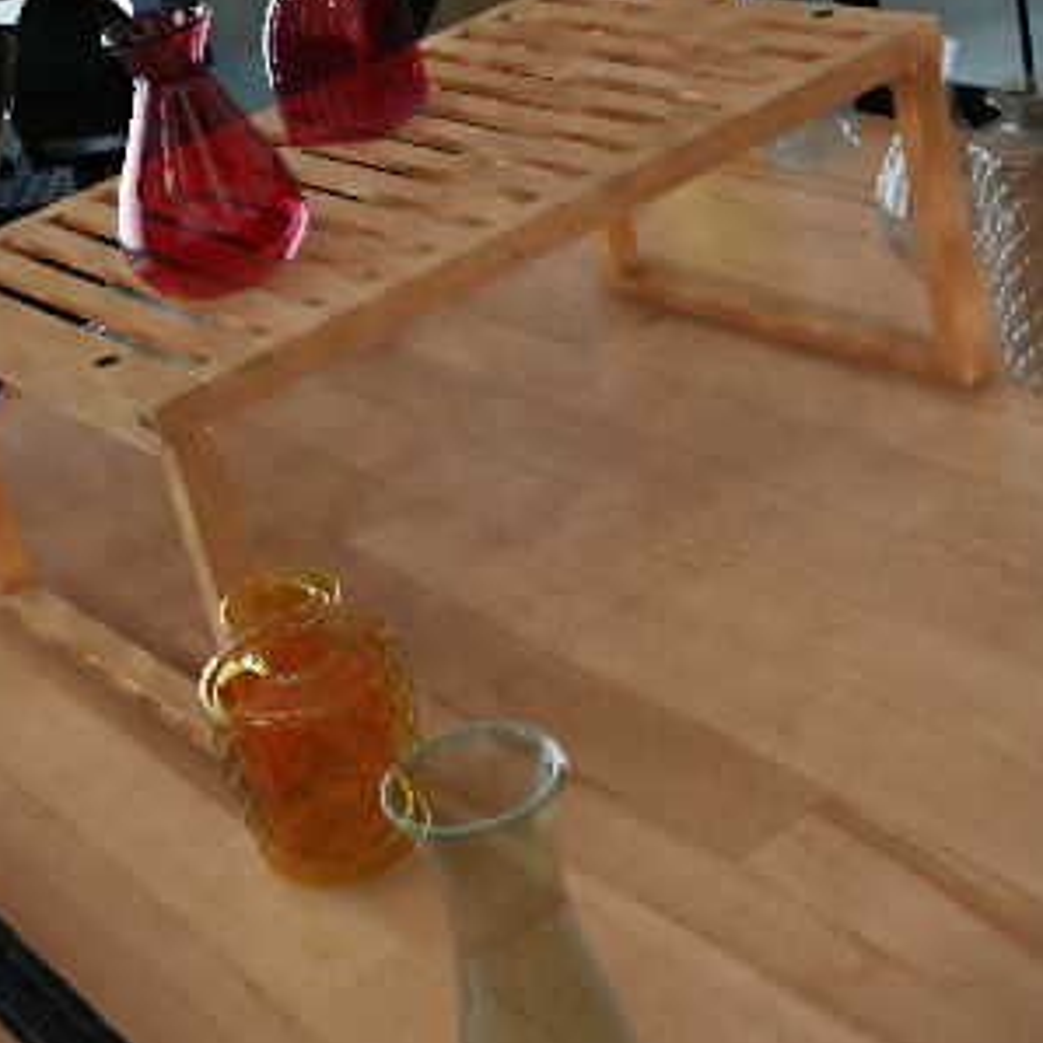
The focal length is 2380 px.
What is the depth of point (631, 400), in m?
1.126
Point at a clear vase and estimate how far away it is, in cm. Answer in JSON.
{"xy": [1041, 218], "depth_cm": 98.7}
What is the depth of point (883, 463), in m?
1.008
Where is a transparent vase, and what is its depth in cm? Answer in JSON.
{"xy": [481, 827], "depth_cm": 59.4}
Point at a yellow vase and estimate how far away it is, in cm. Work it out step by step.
Pixel: (313, 754)
Endpoints: (267, 574), (370, 881)
Apparent span = √((370 - 267)² + (881 - 574)²) = 324 px
Actual span ≈ 11.1 cm
Depth = focal length · actual span / apparent span = 2380 · 11.1 / 324 = 81.5 cm
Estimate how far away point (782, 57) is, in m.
1.018
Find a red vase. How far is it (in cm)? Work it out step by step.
Pixel: (197, 145)
Endpoints: (113, 24), (246, 289)
Apparent span = √((246 - 113)² + (289 - 24)²) = 297 px
Actual span ≈ 11.2 cm
Depth = focal length · actual span / apparent span = 2380 · 11.2 / 297 = 89.8 cm
